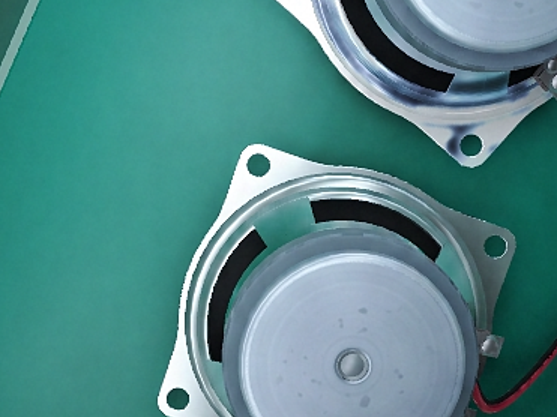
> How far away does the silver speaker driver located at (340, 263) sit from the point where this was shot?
15.5 centimetres
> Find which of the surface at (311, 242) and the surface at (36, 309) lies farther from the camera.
The surface at (36, 309)
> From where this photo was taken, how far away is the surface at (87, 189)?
18.7 centimetres
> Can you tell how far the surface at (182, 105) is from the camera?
18.5 centimetres
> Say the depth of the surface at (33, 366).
19.0 centimetres
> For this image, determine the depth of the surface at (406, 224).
18.8 centimetres
